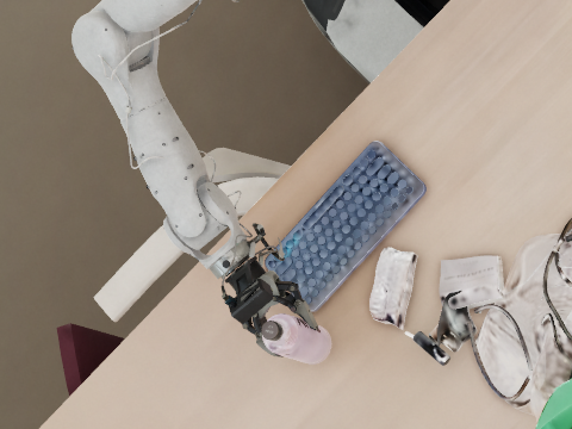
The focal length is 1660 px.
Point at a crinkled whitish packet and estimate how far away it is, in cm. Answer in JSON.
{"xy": [390, 291], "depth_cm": 263.7}
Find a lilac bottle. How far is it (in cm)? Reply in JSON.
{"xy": [297, 348], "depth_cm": 255.0}
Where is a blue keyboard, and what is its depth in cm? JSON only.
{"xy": [353, 198], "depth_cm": 271.6}
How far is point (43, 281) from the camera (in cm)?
388.7
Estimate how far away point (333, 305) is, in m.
2.709
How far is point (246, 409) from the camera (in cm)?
274.2
